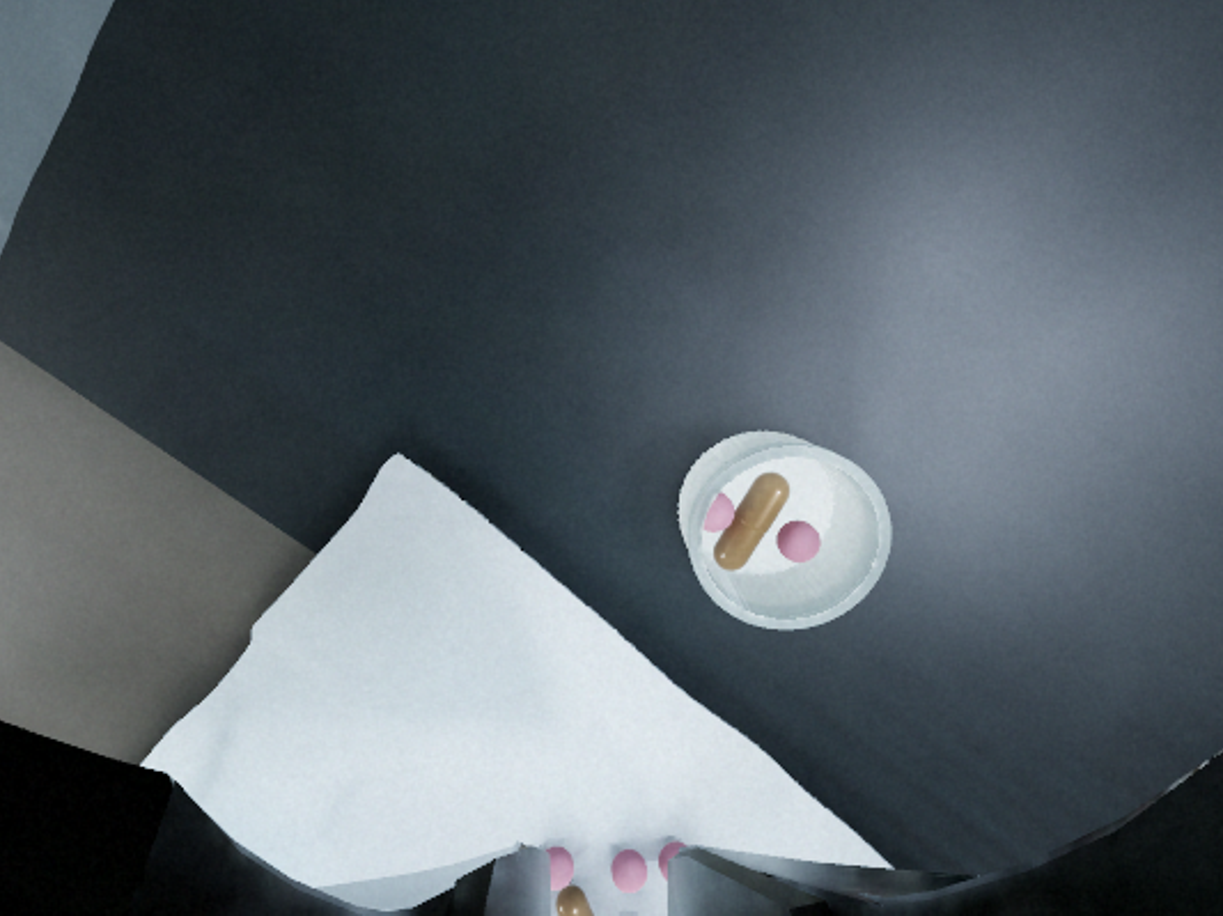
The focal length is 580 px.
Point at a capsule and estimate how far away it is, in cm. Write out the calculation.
Location: (733, 547)
Opposite edges: (720, 566), (781, 475)
Apparent size = √((781 − 720)² + (566 − 475)²) = 110 px
Physical size ≈ 2.0 cm
Depth = focal length × physical size / apparent size = 580 × 2.0 / 110 = 10.5 cm
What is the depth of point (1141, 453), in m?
0.11
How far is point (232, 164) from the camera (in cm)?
10.8
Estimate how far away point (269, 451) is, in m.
0.12
